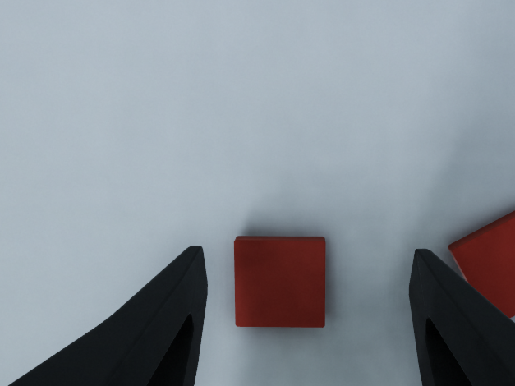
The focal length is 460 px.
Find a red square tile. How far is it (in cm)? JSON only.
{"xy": [278, 282], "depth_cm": 13.1}
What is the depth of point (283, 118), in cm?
13.0
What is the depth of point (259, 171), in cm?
13.2
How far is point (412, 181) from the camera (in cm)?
13.1
